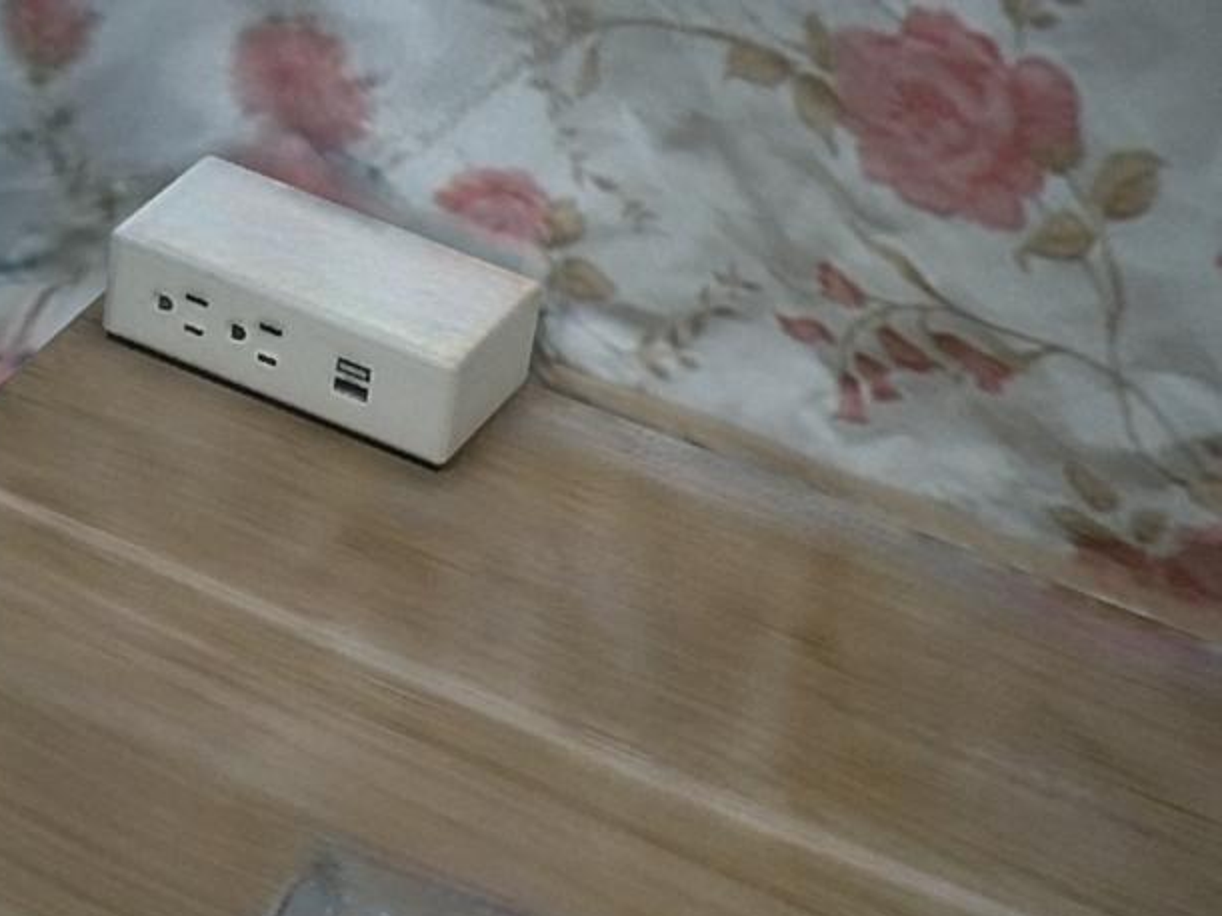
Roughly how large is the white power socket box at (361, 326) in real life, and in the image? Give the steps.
Real size ≈ 15.4 cm
Endpoints: (116, 229), (515, 388)
Size in the image = sqrt((515 - 116)^2 + (388 - 229)^2) = 430 px
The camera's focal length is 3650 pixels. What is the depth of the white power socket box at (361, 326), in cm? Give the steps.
Depth = focal length * real size / size in the image = 3650 * 15.4 / 430 = 130.7 cm
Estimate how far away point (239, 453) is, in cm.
128.5
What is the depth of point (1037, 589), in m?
1.279
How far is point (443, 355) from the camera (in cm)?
126.4
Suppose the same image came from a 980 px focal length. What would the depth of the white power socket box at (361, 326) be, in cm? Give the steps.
Depth = focal length * real size / size in the image = 980 * 15.4 / 430 = 35.1 cm
